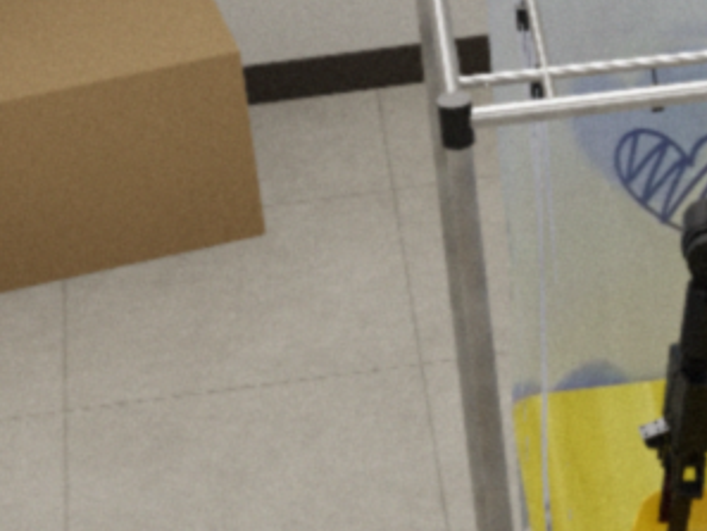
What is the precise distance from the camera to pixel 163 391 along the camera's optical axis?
638.1 centimetres

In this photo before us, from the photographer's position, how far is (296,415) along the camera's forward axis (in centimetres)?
627.2

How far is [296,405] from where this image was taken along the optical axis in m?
6.30

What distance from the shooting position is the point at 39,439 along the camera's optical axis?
20.659 feet

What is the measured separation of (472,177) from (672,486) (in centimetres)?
105.8

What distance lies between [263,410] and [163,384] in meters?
0.20

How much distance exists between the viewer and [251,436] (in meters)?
6.23

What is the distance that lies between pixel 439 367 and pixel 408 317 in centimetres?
17.5

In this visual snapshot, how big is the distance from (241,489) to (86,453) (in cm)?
29.8

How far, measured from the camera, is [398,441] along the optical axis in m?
6.17

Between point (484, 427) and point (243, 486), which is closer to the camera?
point (484, 427)

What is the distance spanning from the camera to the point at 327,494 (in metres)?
6.06

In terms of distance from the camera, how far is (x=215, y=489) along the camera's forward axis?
611.1cm

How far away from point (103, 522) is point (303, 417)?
0.41m

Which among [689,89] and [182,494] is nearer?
[689,89]

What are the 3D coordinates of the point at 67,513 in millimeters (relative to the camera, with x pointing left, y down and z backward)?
(457, 396, -6100)

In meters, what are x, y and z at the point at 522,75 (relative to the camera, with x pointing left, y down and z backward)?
(-0.156, -0.176, -3.527)

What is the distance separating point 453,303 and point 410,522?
1169 millimetres

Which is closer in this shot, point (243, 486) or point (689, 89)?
point (689, 89)

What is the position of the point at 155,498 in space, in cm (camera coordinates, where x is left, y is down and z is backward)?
(31.7, 37.4, -610.7)

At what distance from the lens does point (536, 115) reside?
11.367ft
